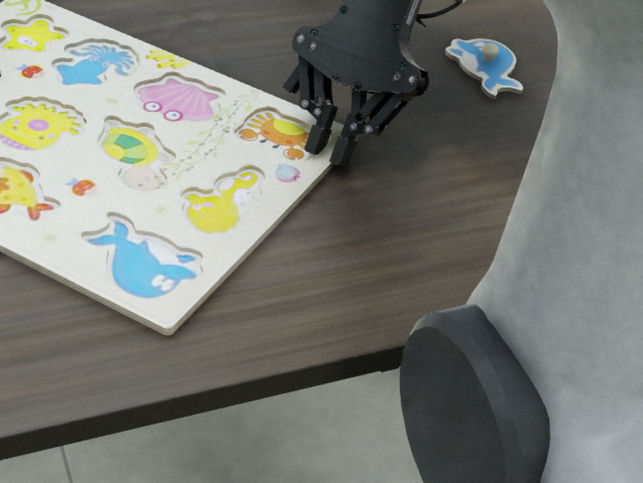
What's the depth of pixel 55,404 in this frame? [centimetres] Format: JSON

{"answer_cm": 52}

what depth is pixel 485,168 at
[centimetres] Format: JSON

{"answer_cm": 70}

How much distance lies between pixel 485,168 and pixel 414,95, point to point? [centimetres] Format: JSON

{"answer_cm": 8}

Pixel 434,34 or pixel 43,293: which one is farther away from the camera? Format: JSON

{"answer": "pixel 434,34"}

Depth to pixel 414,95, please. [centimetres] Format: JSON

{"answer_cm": 67}

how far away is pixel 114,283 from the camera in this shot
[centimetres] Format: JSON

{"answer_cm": 58}

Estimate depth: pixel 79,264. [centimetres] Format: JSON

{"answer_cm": 59}

